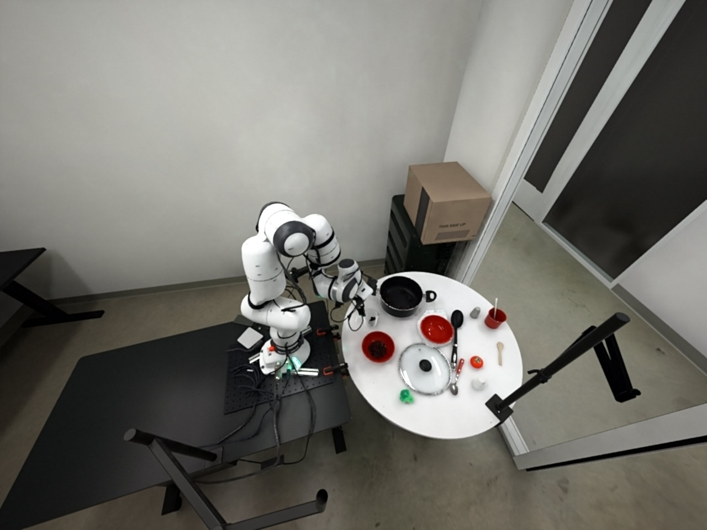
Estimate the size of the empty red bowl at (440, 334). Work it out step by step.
Real size ≈ 16.1 cm
Edges: (425, 317), (448, 341)
Size in the image = √((448 - 425)² + (341 - 317)²) = 33 px
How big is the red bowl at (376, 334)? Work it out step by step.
Real size ≈ 16.3 cm
Edges: (361, 346), (394, 346)
Size in the image = 394 - 361 = 33 px
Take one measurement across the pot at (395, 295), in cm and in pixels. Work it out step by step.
Real size ≈ 25.8 cm
Edges: (382, 308), (418, 283)
Size in the image = √((418 - 382)² + (308 - 283)²) = 44 px
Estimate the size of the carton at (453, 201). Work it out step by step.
Real size ≈ 57.4 cm
Edges: (404, 205), (491, 198)
Size in the image = √((491 - 404)² + (205 - 198)²) = 87 px
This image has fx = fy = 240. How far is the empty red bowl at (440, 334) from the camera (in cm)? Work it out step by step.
Distance = focal length × real size / size in the image = 240 × 16.1 / 33 = 117.1 cm
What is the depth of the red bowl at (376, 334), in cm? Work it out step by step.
Distance = focal length × real size / size in the image = 240 × 16.3 / 33 = 118.5 cm
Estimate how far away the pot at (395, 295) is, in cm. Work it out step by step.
Distance = focal length × real size / size in the image = 240 × 25.8 / 44 = 140.7 cm
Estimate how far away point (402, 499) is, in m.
1.36
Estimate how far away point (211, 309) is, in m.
2.29
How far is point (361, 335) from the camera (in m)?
1.30
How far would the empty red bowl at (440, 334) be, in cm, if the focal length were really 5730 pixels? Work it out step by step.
Distance = focal length × real size / size in the image = 5730 × 16.1 / 33 = 2795.5 cm
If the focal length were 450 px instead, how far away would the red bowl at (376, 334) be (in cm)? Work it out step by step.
Distance = focal length × real size / size in the image = 450 × 16.3 / 33 = 222.3 cm
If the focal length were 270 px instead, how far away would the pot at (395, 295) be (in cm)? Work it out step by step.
Distance = focal length × real size / size in the image = 270 × 25.8 / 44 = 158.3 cm
